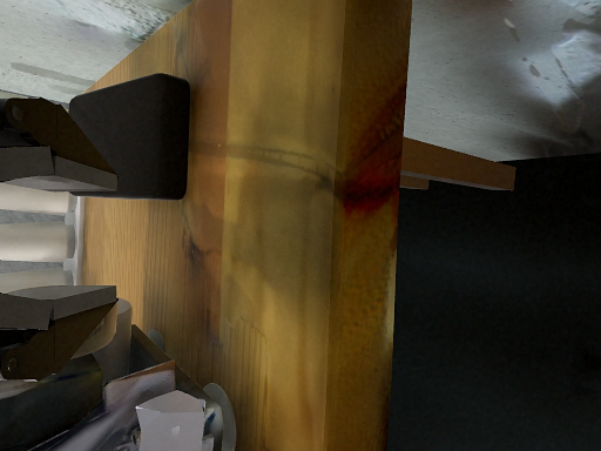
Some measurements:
In this image, is the thread cones at 55,235 over 40 centimetres away from the camera?
A) Yes
B) No
Answer:
A
depth of the spot at 463,426
A) 138.4 centimetres
B) 94.1 centimetres
Answer:
B
distance from the spot at 305,120 to the thread cones at 55,235?
A) 42.6 centimetres
B) 78.0 centimetres
Answer:
A
Tell me how much more distant the spot at 513,223 is than the spot at 305,120.
A) 68.8 centimetres
B) 44.9 centimetres
C) 161.6 centimetres
D) 105.4 centimetres
Answer:
A
